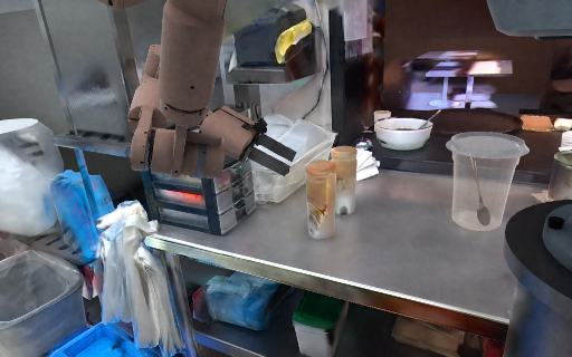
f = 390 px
Is the bottle at pixel (x=325, y=199) more than 1 in in width?
Options: Yes | No
Yes
Before I go further, how long is the bottle at pixel (x=325, y=199)?
Options: 0.7 in | 1.5 in | 3.3 in | 7.1 in
7.1 in
